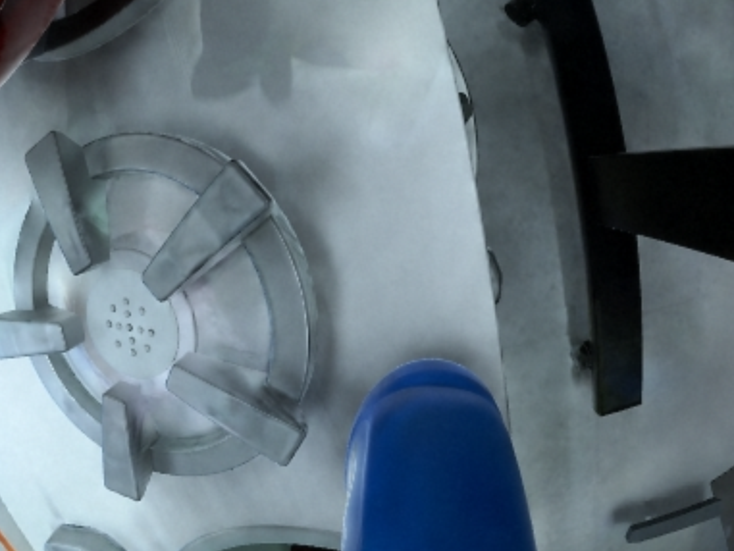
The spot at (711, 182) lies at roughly 0.24 metres from the camera.
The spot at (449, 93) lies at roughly 0.13 metres from the camera.
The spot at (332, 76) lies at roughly 0.13 metres from the camera.
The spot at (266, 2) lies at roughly 0.13 metres from the camera.
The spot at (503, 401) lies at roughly 0.15 metres from the camera.
